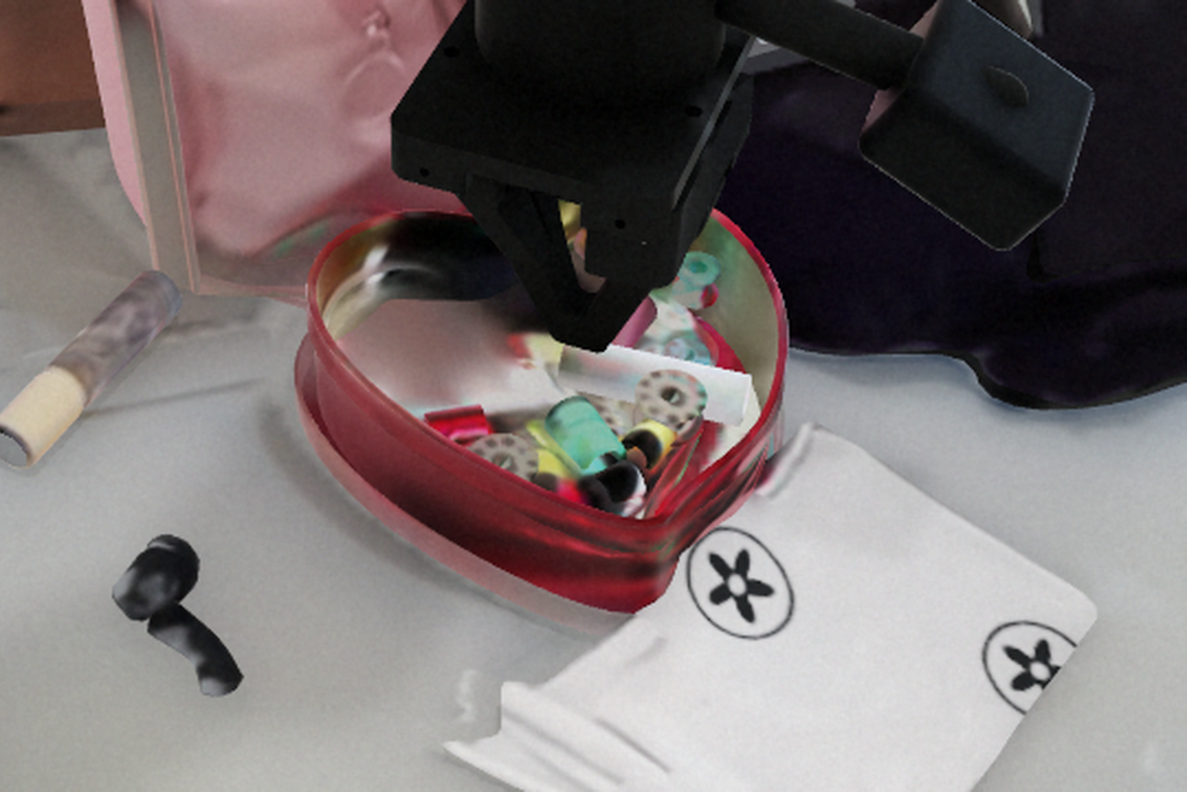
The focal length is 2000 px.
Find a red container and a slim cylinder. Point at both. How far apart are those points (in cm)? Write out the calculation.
Red container: pixel (390, 509), depth ≈ 52.4 cm
Slim cylinder: pixel (78, 372), depth ≈ 55.2 cm
Gap across the image ≈ 9.4 cm
Depth gap = 55.2 - 52.4 = 2.8 cm
Straight-line distance = sqrt(gap across the image^2 + depth gap^2) = sqrt(9.4^2 + 2.8^2) = 9.8 cm
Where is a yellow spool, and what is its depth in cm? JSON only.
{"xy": [660, 441], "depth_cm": 51.7}
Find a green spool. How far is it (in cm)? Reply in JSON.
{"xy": [585, 432], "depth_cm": 51.2}
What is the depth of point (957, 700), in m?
0.487
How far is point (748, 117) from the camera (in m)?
0.479
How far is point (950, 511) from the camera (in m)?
0.526
